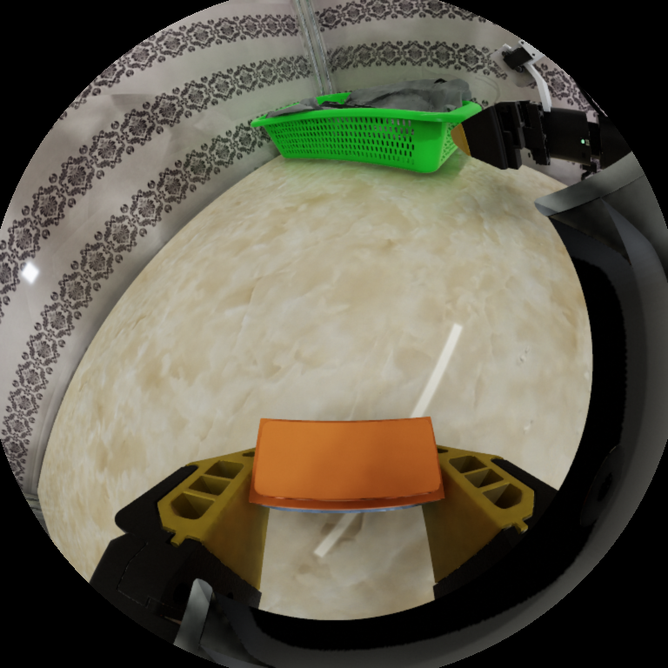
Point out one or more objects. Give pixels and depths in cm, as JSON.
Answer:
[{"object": "green plastic basket", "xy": [437, 148], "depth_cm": 22.8}]

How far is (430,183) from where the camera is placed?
26.0 cm

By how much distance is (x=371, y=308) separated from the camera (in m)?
0.182

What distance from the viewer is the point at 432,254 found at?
19.9 centimetres

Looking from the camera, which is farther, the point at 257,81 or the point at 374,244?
the point at 257,81

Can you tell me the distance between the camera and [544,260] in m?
0.175

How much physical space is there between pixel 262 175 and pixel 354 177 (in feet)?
0.613

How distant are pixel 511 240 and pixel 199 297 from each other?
0.337m

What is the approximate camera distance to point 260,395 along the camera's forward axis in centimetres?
16.4

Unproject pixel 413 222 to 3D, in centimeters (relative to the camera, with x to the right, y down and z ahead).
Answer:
(8.3, -11.7, 22.4)

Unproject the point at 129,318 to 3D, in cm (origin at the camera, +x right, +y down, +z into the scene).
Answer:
(-28.0, -2.1, 24.6)

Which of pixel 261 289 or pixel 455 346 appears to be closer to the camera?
pixel 455 346

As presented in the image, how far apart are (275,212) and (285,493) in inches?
11.99

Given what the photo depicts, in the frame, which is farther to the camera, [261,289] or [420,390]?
[261,289]

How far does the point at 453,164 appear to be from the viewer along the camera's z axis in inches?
11.22

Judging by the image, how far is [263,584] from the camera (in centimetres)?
9.5

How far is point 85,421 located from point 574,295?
0.587 metres

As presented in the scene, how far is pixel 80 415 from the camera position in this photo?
0.188 m
